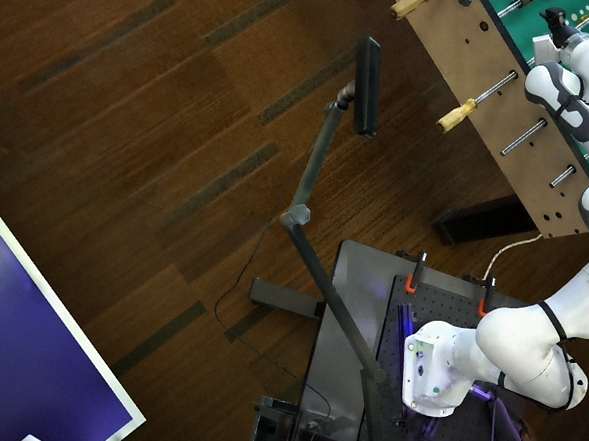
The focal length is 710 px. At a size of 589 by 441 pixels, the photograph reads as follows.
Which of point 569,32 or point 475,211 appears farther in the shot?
point 475,211

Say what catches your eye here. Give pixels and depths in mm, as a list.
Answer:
- foosball rod (445, 121): 1772 mm

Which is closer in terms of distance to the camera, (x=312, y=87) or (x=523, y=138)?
(x=523, y=138)

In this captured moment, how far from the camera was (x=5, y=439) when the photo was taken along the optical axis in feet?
4.60

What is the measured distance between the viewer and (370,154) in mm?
2640

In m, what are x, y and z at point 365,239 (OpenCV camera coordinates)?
(0.260, 0.068, 2.587)

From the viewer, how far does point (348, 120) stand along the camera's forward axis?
2.62 m

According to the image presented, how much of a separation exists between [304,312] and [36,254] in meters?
0.87

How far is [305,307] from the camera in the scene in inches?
93.22

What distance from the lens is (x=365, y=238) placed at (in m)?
2.59

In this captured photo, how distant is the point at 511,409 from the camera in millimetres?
1806

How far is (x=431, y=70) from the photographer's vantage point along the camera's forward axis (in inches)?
109.59

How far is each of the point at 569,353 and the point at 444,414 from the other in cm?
137.8

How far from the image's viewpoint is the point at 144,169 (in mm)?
2334

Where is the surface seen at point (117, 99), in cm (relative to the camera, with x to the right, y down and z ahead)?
(-57.9, -39.6, 233.3)

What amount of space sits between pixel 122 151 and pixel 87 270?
0.40m

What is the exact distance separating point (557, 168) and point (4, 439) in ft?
4.98
